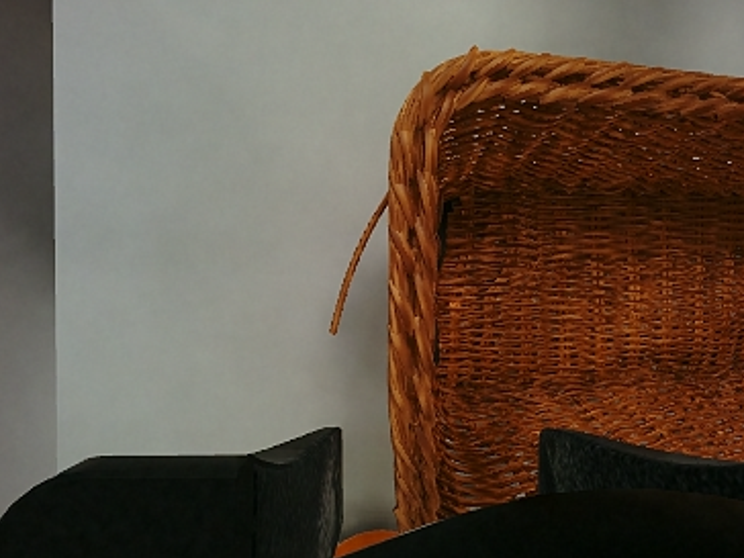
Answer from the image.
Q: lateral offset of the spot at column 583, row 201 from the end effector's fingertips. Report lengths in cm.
right: 9.6cm
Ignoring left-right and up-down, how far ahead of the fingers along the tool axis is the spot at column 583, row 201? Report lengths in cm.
11.7cm
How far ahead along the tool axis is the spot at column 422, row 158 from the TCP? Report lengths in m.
0.015m
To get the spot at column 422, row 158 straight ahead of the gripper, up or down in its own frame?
up
